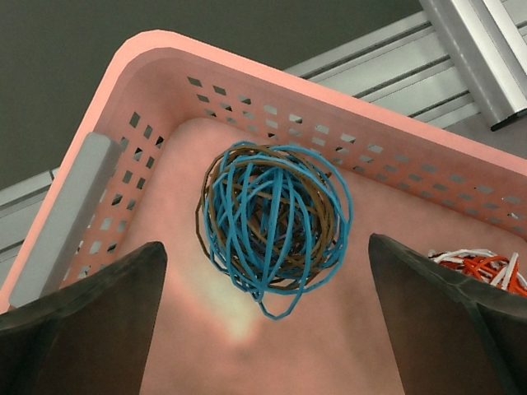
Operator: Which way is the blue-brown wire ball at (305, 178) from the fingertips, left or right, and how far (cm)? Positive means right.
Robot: +2.2
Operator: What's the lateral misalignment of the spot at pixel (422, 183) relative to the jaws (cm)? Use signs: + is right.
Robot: +9.9
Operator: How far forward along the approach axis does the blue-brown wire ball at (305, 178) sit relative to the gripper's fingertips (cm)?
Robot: 5.0
